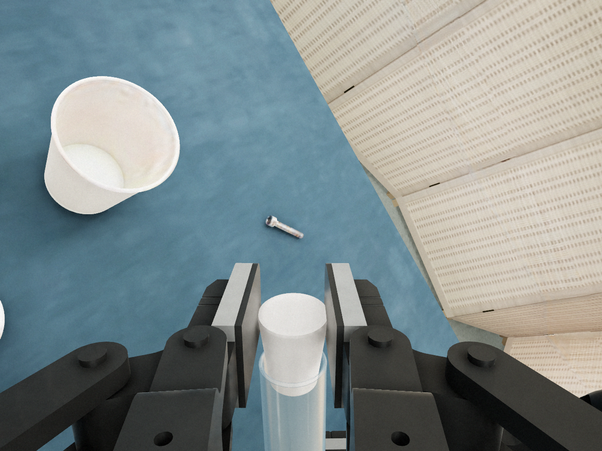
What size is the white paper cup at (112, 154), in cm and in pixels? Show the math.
Actual size ≈ 8.8 cm
Edge pixels: (106, 209), (121, 78)
Size in pixels = √((121 − 106)² + (209 − 78)²) = 132 px
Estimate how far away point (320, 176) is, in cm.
49.1
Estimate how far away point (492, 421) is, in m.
0.080
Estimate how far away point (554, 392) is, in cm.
7.4
